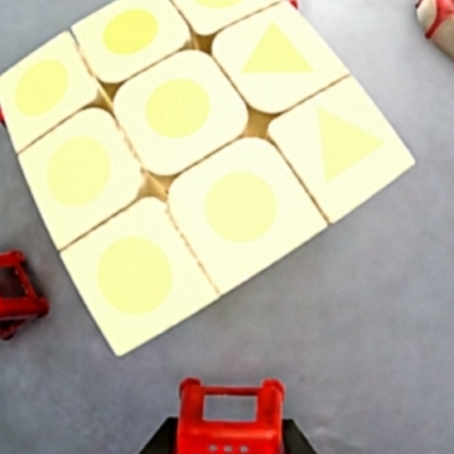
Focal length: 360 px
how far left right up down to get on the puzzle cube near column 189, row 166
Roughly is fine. left by 0.01 m / up by 0.09 m
